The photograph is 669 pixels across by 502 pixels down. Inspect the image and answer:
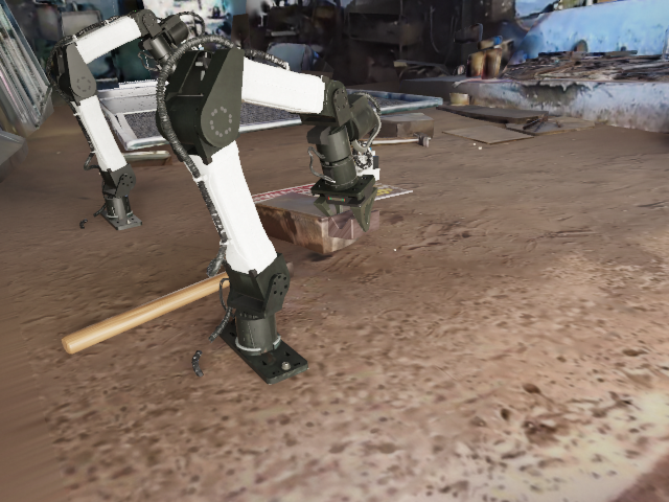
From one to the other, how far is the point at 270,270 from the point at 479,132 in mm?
2111

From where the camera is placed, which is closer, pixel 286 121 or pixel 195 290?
pixel 195 290

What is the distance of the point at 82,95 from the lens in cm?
135.8

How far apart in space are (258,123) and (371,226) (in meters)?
1.567

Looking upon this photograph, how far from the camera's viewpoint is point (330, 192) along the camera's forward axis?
0.958m

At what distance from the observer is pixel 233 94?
2.248ft

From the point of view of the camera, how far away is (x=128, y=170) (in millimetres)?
1497

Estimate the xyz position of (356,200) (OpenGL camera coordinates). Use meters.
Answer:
(0.039, 0.088, -0.952)

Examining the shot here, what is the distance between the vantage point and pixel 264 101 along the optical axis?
2.502ft

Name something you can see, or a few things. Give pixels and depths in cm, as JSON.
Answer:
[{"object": "wooden handled hammer", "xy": [85, 338], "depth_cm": 89.2}]

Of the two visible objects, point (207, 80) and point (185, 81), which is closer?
point (207, 80)

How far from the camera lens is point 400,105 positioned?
8.965 ft

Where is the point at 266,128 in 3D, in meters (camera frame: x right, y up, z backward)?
(-0.308, 0.553, -2.473)

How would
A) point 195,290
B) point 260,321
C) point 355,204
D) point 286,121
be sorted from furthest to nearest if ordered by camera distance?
point 286,121 > point 195,290 > point 355,204 > point 260,321

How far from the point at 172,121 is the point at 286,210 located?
589 millimetres

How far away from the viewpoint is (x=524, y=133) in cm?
259.4

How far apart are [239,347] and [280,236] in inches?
19.80

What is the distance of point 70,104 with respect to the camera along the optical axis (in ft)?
4.529
